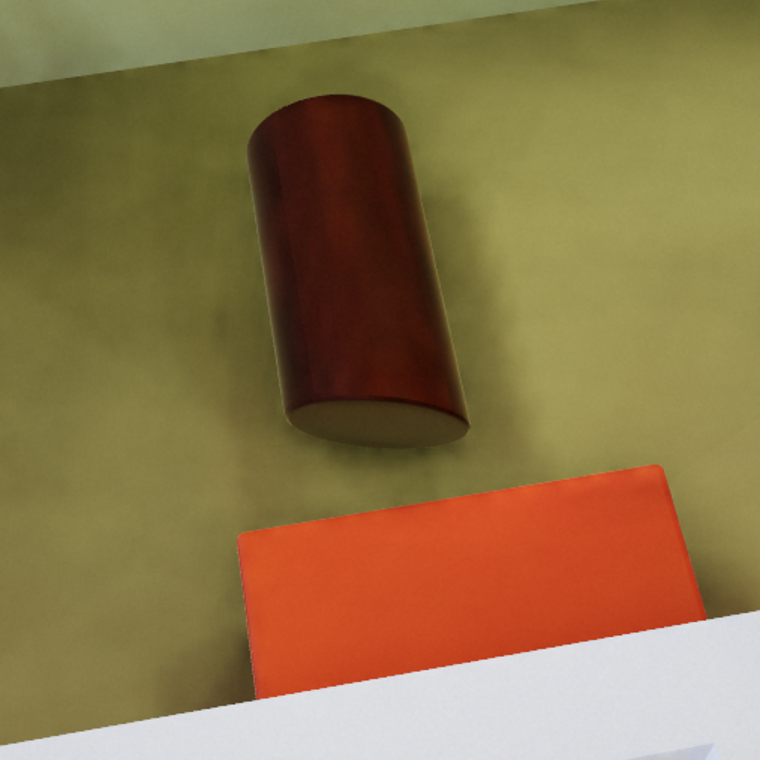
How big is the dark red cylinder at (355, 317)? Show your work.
Real size ~ 5.9 cm
Edges: (307, 97), (384, 449)
Size in the image = sqrt((384 - 307)**2 + (449 - 97)**2) = 360 px
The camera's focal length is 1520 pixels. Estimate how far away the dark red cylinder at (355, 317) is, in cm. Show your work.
Depth = focal length * real size / size in the image = 1520 * 5.9 / 360 = 24.9 cm
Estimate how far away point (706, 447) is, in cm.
24.7
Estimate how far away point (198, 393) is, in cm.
25.4
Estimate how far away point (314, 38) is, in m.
0.293
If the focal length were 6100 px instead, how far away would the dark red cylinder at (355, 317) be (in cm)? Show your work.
Depth = focal length * real size / size in the image = 6100 * 5.9 / 360 = 100.0 cm
